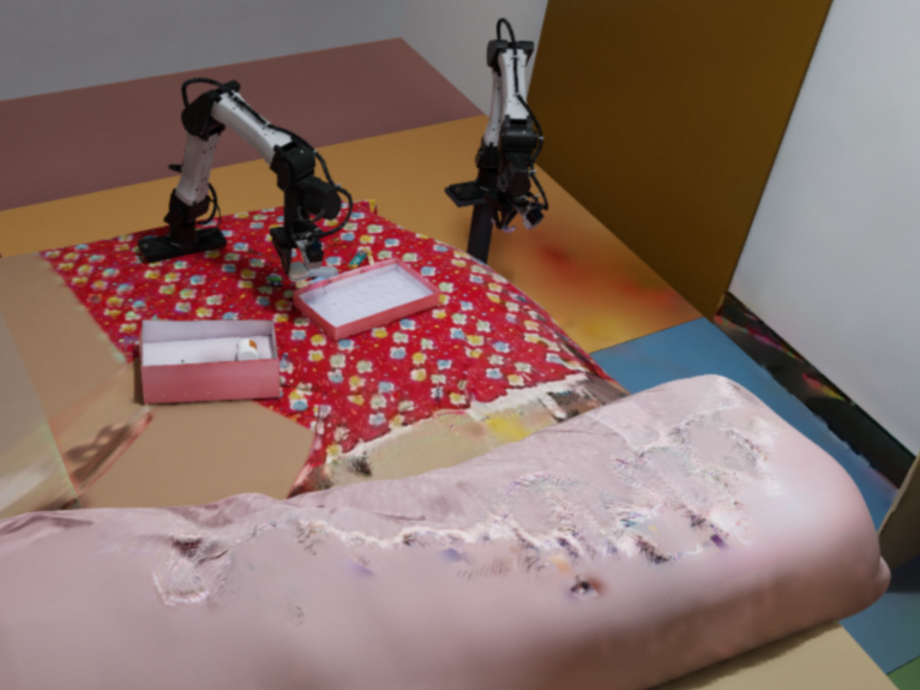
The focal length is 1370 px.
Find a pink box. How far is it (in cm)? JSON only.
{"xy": [220, 352], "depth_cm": 287.7}
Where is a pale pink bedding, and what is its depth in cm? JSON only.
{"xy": [420, 649], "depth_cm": 217.7}
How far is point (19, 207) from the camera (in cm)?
400.6
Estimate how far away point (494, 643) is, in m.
2.194
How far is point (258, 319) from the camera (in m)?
3.009
